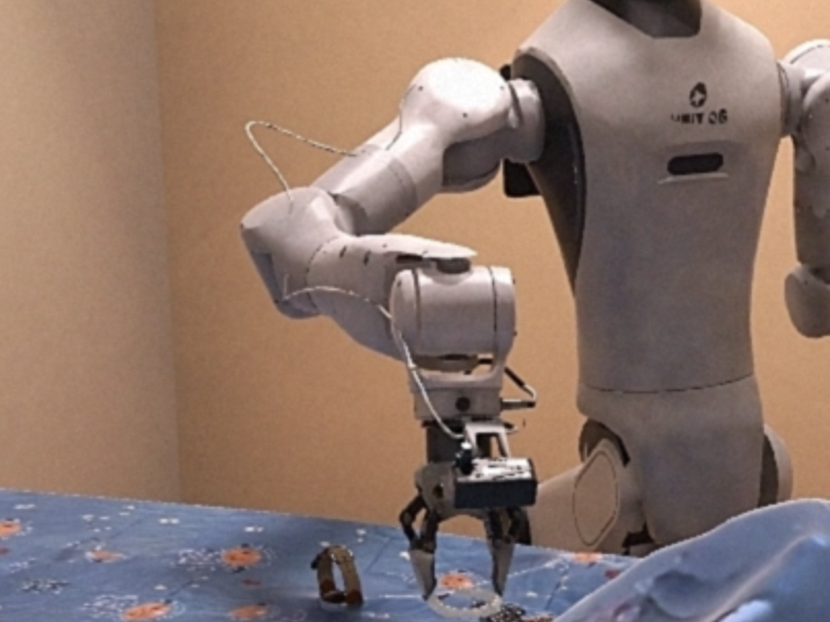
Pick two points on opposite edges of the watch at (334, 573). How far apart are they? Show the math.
Physical size: about 6.2 cm
Edges: (330, 548), (342, 611)
Size in pixels = sqrt((342 - 330)^2 + (611 - 548)^2) = 64 px
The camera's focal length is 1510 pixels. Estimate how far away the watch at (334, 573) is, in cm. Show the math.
Distance = focal length * physical size / size in pixels = 1510 * 6.2 / 64 = 146.3 cm
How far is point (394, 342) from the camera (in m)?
1.350
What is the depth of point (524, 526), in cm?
215.8
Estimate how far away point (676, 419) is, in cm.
179.5
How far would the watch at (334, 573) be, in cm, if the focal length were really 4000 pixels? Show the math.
Distance = focal length * physical size / size in pixels = 4000 * 6.2 / 64 = 387.5 cm
